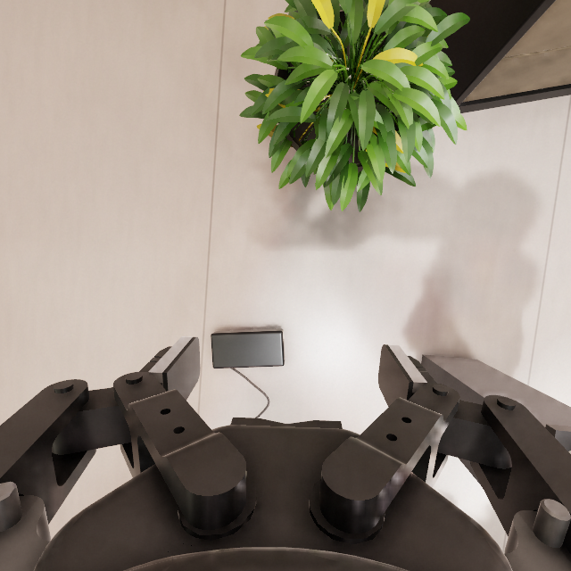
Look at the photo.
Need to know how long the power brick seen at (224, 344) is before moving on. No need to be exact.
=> 0.18 metres
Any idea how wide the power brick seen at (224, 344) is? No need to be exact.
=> 0.09 metres
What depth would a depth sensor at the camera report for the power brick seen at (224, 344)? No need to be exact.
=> 0.79 metres
